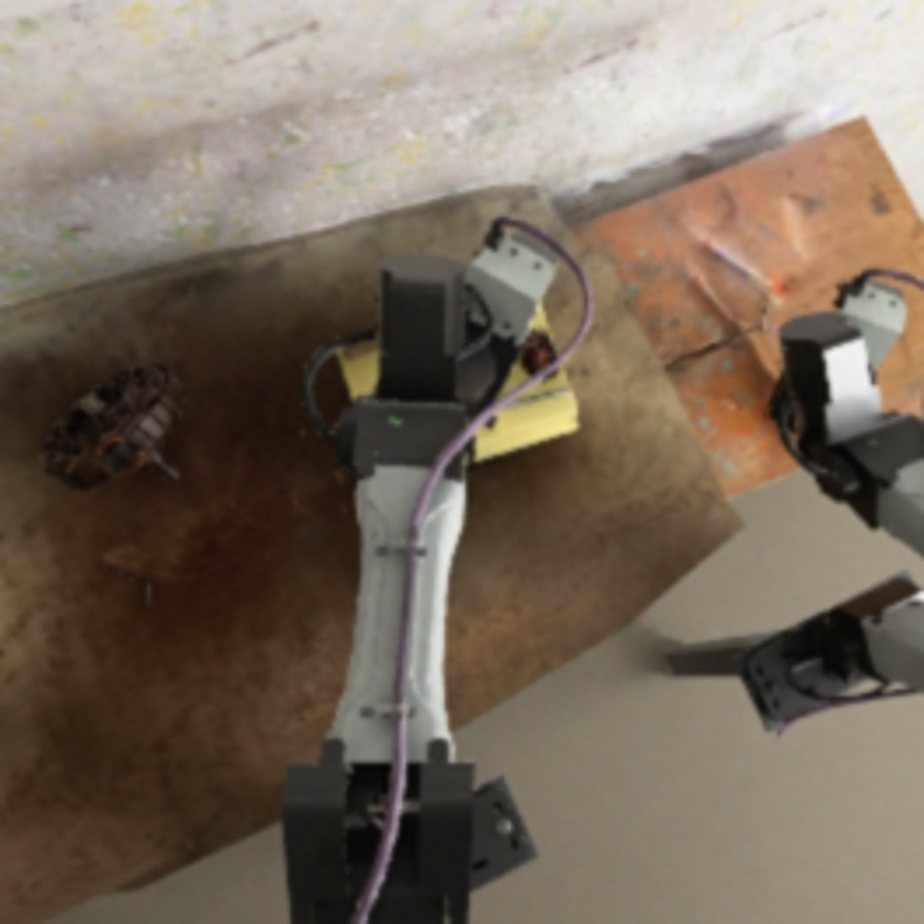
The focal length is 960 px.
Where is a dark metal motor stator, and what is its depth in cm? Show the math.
Pixel: (89, 446)
Endpoints: (52, 436), (177, 421)
Span in pixels = sqrt((177 - 52)^2 + (436 - 421)^2) = 126 px
Actual span ≈ 11.4 cm
Depth = focal length * actual span / span in pixels = 960 * 11.4 / 126 = 86.9 cm
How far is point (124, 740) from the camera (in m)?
0.862
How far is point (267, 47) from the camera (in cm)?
68.8
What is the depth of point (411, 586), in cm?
52.4
